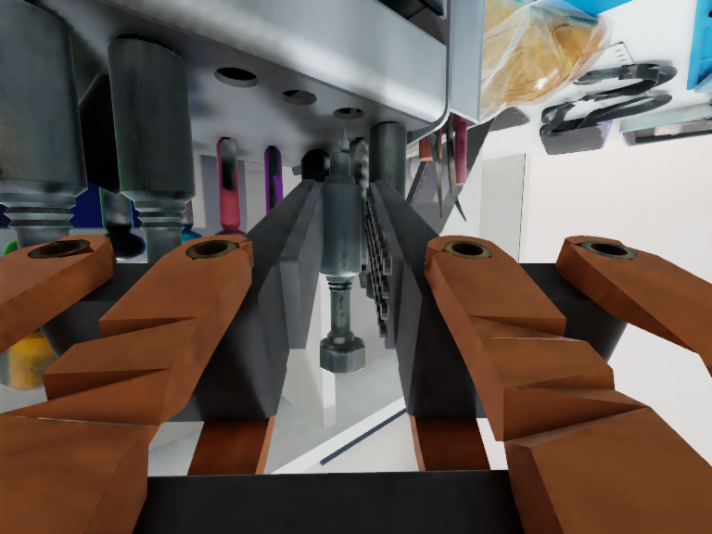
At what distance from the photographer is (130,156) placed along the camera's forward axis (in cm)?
6.5

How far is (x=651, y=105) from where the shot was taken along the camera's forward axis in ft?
1.03

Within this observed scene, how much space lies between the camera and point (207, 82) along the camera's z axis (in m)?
0.09

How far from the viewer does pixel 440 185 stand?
141 millimetres

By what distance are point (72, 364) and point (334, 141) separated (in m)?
0.14

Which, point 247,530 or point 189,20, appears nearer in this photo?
point 247,530

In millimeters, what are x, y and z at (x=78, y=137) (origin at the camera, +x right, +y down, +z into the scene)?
(-57, -26, 62)

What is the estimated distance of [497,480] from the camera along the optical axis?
0.75 inches

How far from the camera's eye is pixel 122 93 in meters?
0.06

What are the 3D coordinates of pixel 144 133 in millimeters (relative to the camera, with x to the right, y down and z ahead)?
(-46, -29, 65)

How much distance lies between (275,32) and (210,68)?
20 mm

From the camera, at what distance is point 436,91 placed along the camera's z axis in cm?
11.2

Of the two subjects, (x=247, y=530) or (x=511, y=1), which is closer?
(x=247, y=530)

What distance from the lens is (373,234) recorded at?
0.262 feet

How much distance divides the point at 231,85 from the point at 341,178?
0.135ft

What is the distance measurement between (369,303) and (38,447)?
1.432ft

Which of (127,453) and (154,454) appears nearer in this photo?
(127,453)
